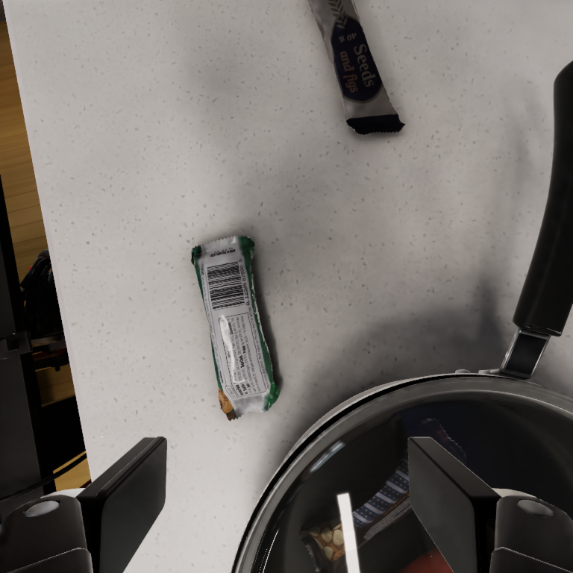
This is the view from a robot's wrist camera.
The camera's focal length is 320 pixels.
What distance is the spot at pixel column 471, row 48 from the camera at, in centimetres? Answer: about 27.8 cm
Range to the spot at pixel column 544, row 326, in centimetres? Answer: about 18.0 cm
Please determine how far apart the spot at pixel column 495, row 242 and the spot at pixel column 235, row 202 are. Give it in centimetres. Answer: about 21.1 cm
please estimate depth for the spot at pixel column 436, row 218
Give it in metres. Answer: about 0.261 m
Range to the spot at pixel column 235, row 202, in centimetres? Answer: about 26.3 cm
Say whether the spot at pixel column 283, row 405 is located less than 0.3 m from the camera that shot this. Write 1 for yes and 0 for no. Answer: 1
